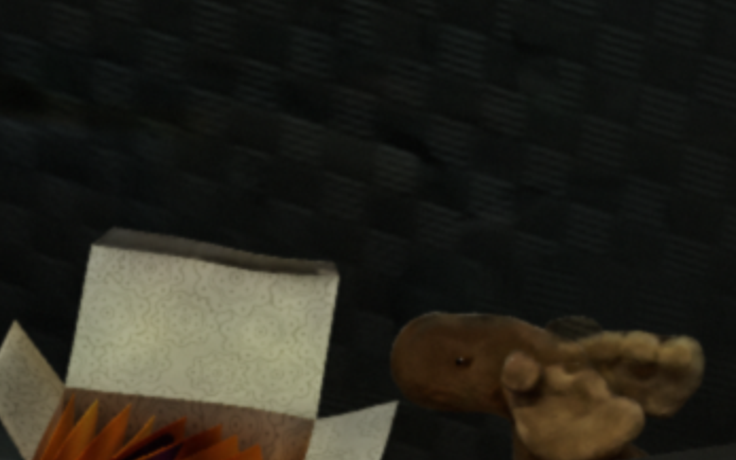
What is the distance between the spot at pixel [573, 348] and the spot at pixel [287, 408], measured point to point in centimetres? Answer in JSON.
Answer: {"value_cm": 16}
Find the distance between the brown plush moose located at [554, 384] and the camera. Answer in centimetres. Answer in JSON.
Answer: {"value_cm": 134}
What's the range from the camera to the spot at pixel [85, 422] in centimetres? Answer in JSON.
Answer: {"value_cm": 145}
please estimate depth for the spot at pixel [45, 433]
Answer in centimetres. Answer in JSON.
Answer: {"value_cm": 142}
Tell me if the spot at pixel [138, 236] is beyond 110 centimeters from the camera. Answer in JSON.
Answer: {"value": true}
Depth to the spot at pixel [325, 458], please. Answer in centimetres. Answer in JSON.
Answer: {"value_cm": 141}
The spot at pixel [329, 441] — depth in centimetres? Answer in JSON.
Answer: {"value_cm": 143}
